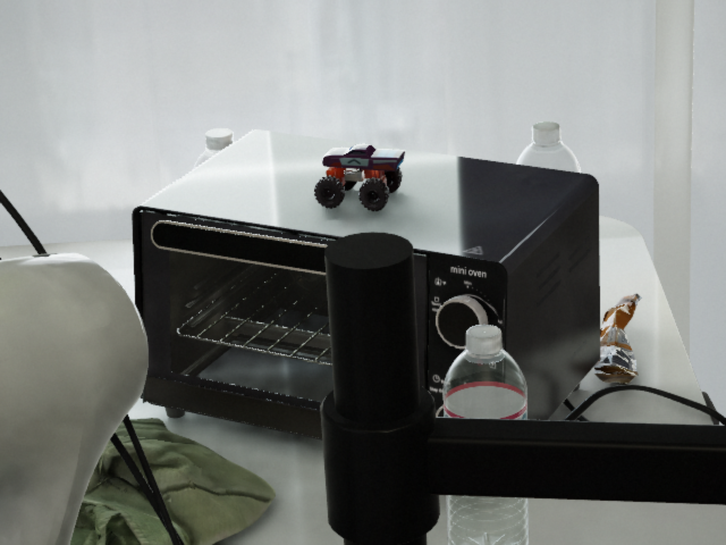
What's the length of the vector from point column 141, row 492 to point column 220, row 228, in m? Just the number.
0.24
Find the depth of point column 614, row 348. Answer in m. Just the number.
1.87
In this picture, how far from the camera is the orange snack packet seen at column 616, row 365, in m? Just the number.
1.83
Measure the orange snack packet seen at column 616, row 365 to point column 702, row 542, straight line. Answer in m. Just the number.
0.27
